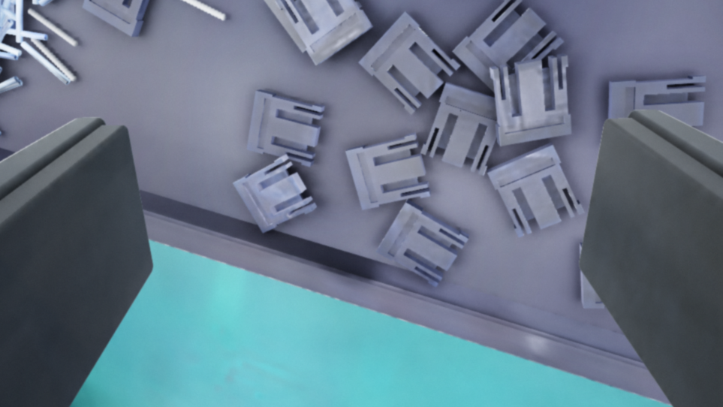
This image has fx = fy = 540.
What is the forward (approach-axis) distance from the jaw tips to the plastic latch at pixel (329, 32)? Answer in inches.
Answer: Approx. 3.3 inches.
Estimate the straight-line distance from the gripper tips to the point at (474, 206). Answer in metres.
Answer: The fingertips are 0.091 metres from the point at (474, 206).
